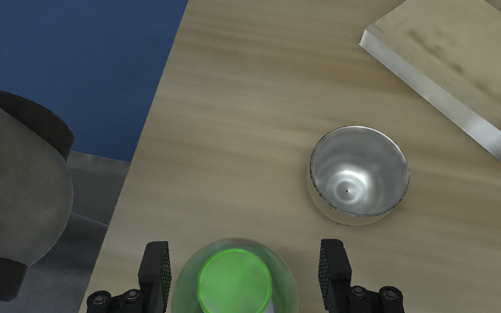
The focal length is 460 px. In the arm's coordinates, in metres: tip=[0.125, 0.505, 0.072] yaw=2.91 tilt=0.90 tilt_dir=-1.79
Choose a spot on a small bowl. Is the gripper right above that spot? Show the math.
Small bowl: at (341, 187)
Spot straight below the gripper: (245, 269)
Gap right in the image: about 0.087 m
Gap up in the image: about 0.109 m
Image right, in the arm's axes = (cos(yaw), sin(yaw)) = (cos(2.91), sin(2.91)) = (-0.973, 0.230)
Image up, in the arm's axes = (-sin(yaw), cos(yaw)) = (-0.230, -0.973)
Move = gap right * image right + gap up * image up = 0.087 * (-0.973, 0.230) + 0.109 * (-0.230, -0.973) = (-0.110, -0.086) m
New position = tip + move = (0.125, 0.505) + (-0.110, -0.086) = (0.015, 0.419) m
Length of the move = sqrt((-0.110)^2 + (-0.086)^2) = 0.140 m
Lined up (within 0.02 m)? 0.140 >= 0.02, so no
